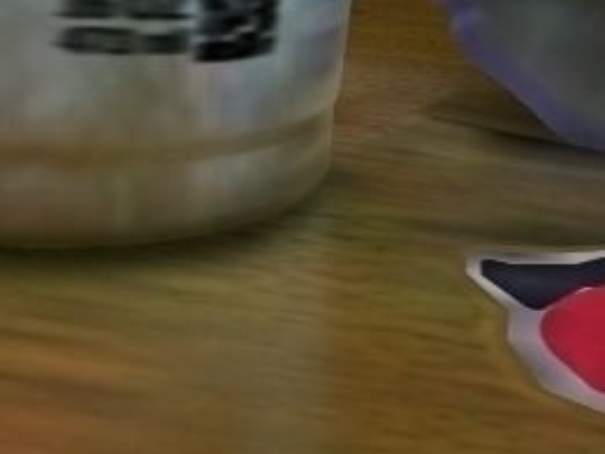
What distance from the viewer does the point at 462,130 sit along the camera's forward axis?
0.618ft

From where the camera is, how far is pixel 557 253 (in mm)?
141

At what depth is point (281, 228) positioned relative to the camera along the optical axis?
14.3cm

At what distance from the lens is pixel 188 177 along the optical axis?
13.2cm

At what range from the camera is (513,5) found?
19.1cm

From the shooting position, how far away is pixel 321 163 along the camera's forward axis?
0.495 feet

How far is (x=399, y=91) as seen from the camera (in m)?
0.209

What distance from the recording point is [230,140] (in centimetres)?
13.3

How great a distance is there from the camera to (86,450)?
0.315 ft
